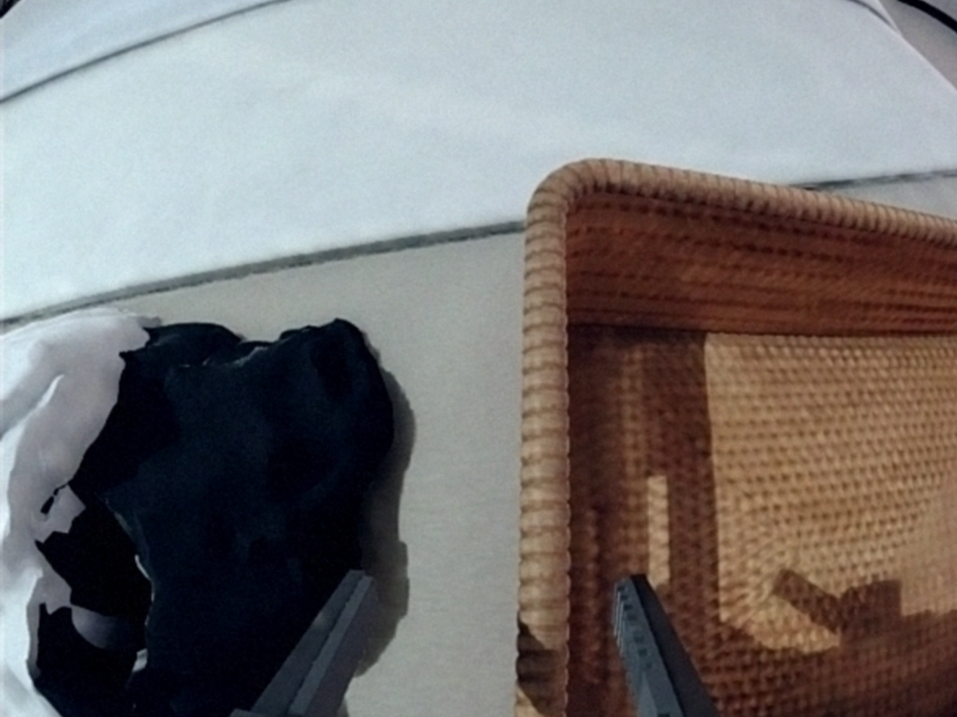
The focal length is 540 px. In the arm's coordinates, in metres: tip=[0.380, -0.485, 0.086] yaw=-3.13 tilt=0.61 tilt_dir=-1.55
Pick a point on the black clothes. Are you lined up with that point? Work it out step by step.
Black clothes: at (209, 597)
Where the gripper would land if it went straight down: (512, 610)
Gap right in the picture: about -0.122 m
Gap up in the picture: about -0.009 m, after correcting for the viewing angle (in raw pixels, the point is above the landing spot)
Picture right, in the arm's axes = (cos(yaw), sin(yaw)) = (cos(-3.13), sin(-3.13)) = (-1.000, -0.012)
Picture up, in the arm's axes = (-sin(yaw), cos(yaw)) = (0.012, -1.000)
Move = gap right * picture right + gap up * picture up = -0.122 * (-1.000, -0.012) + (-0.009) * (0.012, -1.000) = (0.122, 0.010) m
Target = tip + move = (0.380, -0.485) + (0.122, 0.010) = (0.502, -0.475) m
Distance to move = sqrt(0.122^2 + 0.010^2) = 0.122 m
Lined up (within 0.02 m)? 0.122 >= 0.02, so no
